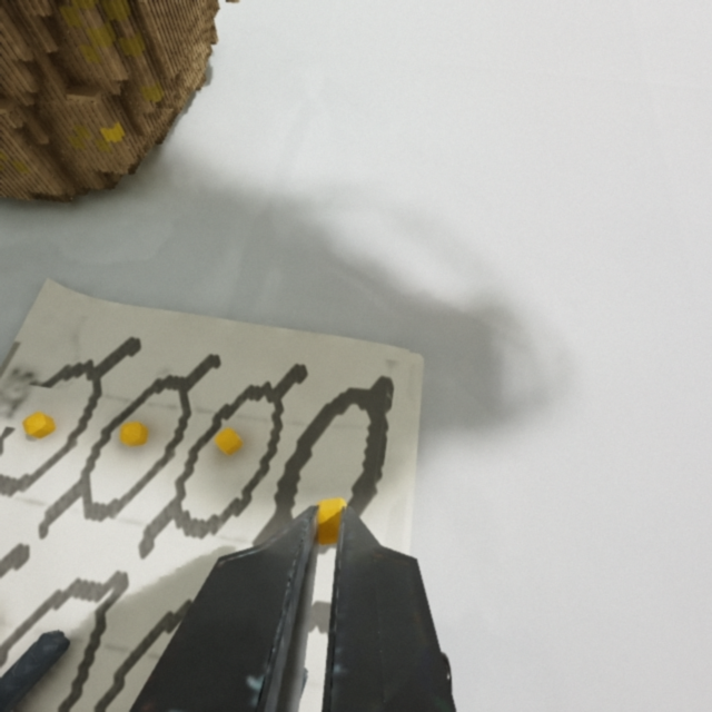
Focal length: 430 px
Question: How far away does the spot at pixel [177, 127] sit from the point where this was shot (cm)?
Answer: 25.0 cm

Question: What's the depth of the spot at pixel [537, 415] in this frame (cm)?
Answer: 17.3 cm

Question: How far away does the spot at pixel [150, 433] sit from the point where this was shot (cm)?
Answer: 16.7 cm

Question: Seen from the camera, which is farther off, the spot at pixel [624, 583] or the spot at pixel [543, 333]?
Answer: the spot at pixel [543, 333]

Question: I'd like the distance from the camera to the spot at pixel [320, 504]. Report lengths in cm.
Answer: 9.7 cm

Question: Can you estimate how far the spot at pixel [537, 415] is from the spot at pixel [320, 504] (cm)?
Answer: 11.2 cm

